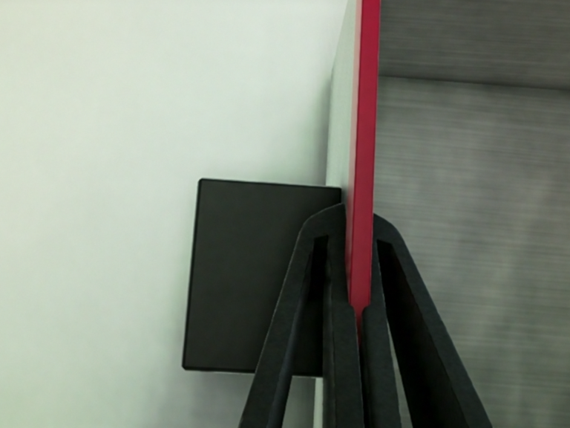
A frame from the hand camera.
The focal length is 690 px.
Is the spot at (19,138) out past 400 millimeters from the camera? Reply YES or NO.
NO.
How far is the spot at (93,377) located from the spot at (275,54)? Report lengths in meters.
0.094
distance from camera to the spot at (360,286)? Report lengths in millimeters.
98
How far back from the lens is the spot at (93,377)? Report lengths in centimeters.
16.8
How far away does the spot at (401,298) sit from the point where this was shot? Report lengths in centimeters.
10.7
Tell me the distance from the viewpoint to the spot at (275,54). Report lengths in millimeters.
184
